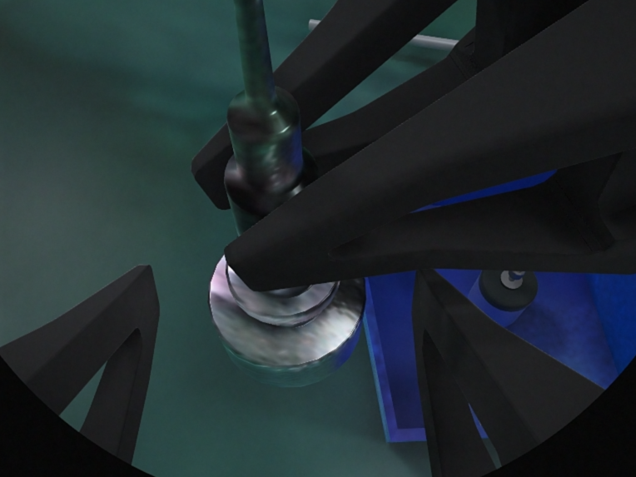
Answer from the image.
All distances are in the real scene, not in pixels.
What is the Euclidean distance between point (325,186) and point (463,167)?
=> 1.9 centimetres.
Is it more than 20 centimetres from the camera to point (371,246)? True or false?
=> False.
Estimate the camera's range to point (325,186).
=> 8.5 centimetres.
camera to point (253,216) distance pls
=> 9.2 centimetres.
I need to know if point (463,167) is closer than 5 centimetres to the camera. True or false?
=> False.
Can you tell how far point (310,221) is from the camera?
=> 8.5 centimetres.
